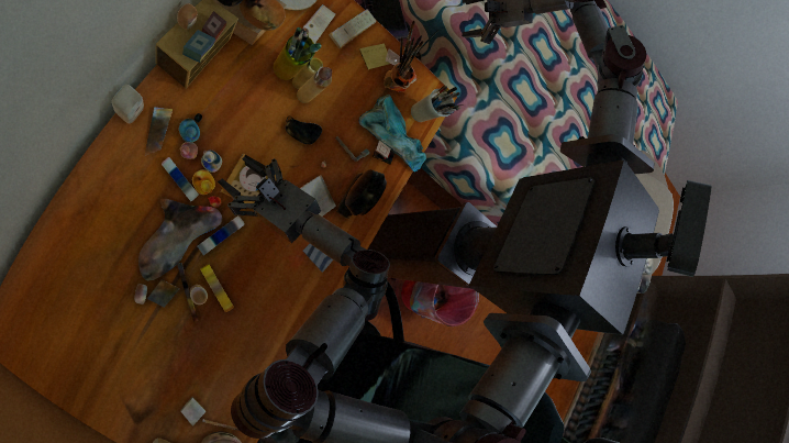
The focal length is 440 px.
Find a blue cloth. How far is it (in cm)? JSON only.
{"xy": [384, 128], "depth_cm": 107.6}
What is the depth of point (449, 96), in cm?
106.0
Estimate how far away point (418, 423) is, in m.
0.602
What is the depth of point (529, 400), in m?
0.609
